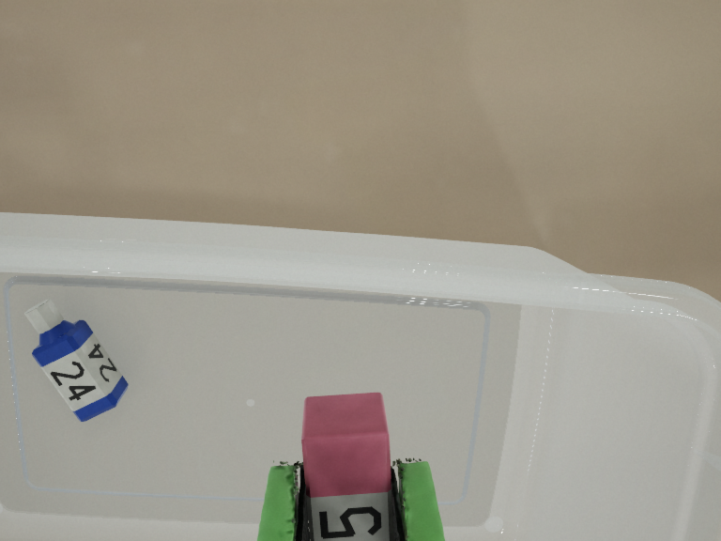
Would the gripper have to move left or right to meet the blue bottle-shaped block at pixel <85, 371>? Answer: left
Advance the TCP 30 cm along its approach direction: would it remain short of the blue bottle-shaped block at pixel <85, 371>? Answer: No
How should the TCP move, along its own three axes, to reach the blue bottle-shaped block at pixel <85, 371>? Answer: Left: 11.0 cm, down: 2.6 cm and forward: 12.7 cm
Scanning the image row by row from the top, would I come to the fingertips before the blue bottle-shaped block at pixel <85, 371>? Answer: No
